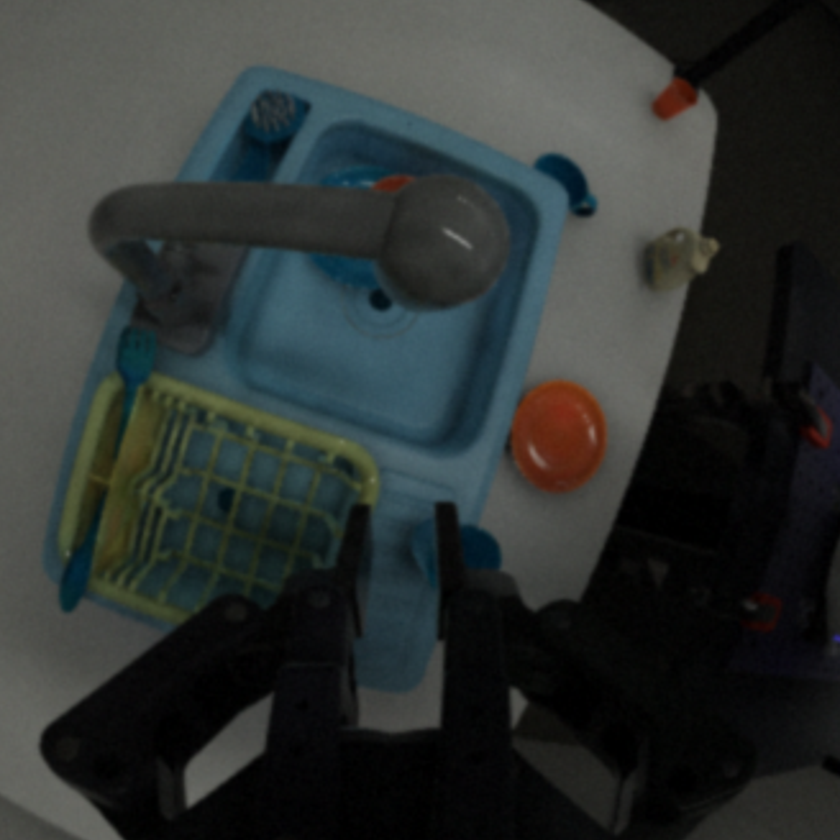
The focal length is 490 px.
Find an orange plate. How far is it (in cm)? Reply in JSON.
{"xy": [549, 416], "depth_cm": 42.4}
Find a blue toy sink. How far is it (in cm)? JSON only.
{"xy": [175, 236], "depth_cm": 11.6}
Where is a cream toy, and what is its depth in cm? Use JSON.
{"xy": [669, 257], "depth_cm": 42.7}
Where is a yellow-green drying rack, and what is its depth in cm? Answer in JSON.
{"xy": [126, 505], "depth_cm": 26.6}
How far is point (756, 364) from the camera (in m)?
1.378
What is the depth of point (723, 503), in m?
0.517
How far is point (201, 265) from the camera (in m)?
0.254
